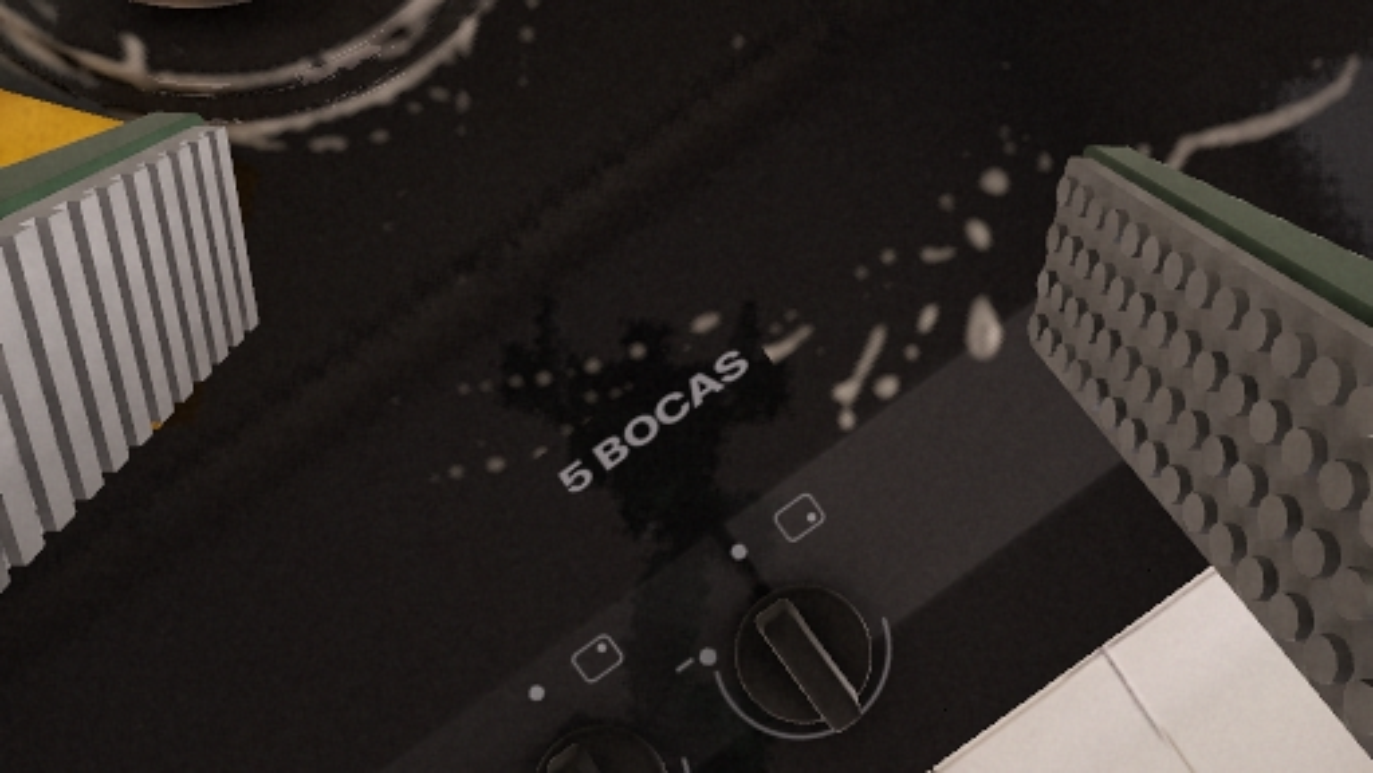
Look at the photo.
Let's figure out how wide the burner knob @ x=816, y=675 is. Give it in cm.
About 4.0 cm, judging by the image.
